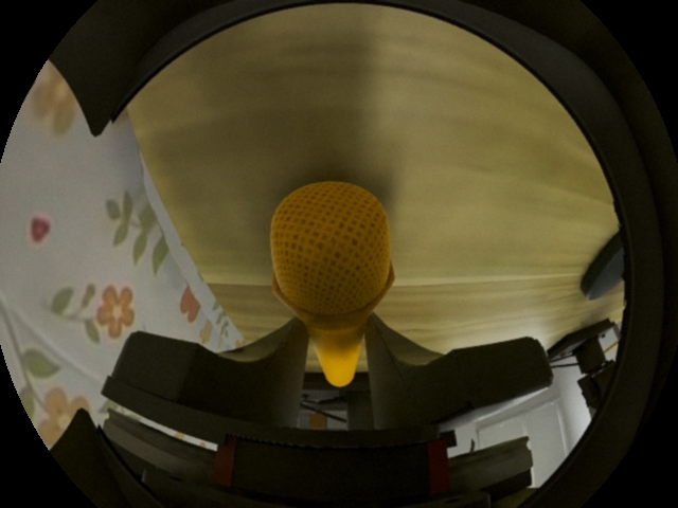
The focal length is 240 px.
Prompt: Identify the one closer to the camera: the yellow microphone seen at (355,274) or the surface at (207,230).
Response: yellow microphone seen at (355,274)

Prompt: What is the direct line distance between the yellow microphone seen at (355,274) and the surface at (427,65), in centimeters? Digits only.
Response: 7.7

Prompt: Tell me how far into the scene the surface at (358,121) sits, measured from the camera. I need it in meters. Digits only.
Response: 0.079

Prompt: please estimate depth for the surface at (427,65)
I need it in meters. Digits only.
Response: 0.062

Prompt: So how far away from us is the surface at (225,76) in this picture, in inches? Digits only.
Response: 2.5

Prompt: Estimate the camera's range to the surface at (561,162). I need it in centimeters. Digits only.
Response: 8.1

